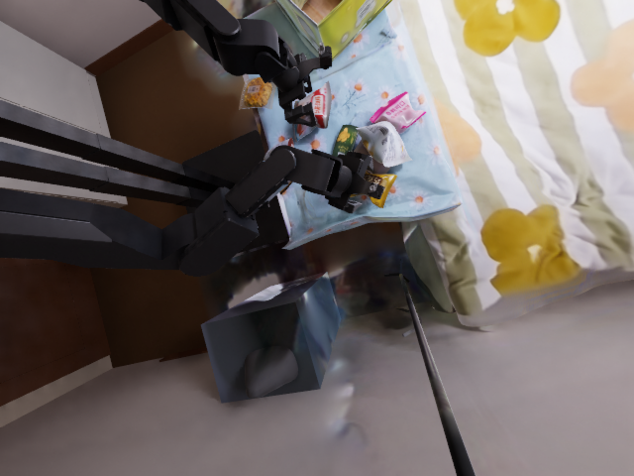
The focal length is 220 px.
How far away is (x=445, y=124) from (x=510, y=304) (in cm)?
55.3

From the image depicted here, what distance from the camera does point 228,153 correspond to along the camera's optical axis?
4.021 ft

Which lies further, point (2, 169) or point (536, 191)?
point (536, 191)

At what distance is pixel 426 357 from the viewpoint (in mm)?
417

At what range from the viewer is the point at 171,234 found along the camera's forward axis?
449 mm

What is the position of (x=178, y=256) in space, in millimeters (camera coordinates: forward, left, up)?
(432, 269, -36)

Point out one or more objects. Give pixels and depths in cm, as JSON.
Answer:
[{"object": "grey rounded block", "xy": [270, 373], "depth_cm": 69.3}, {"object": "pale snack bag", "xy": [385, 142], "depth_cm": 49.3}, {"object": "waffle", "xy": [256, 92], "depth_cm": 62.9}]

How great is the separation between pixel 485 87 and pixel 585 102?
10.27 inches

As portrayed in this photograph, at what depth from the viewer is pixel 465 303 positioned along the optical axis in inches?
25.06

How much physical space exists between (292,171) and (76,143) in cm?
59.6

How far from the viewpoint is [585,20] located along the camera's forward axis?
0.624 m

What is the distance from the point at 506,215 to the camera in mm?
632

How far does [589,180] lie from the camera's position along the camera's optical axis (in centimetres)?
63.4

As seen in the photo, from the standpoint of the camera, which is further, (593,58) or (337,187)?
(593,58)

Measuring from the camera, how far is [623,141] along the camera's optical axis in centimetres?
61.0

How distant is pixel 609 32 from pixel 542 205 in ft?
1.654

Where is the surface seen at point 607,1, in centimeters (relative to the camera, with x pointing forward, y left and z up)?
(61.0, -79.9, 64.9)

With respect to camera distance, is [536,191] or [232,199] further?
[536,191]
